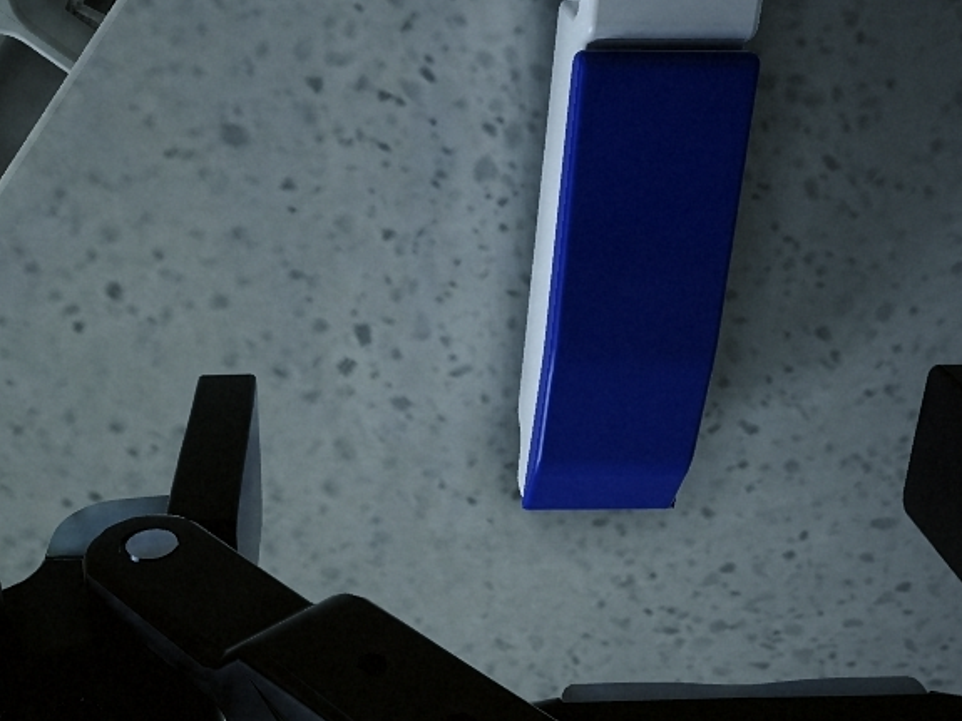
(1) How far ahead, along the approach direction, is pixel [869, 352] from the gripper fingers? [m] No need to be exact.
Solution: 0.09 metres
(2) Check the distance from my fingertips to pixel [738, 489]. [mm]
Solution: 129 millimetres
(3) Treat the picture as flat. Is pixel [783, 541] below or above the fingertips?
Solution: Below
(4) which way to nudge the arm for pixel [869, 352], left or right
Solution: Right
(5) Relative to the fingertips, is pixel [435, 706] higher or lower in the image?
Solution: Lower
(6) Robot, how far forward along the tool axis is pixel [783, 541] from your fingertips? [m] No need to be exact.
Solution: 0.09 metres
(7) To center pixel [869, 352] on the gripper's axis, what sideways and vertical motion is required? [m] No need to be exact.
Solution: Right: 0.08 metres, down: 0.03 metres
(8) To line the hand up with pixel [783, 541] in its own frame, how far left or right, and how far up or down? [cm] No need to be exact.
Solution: Right: 7 centimetres, down: 8 centimetres
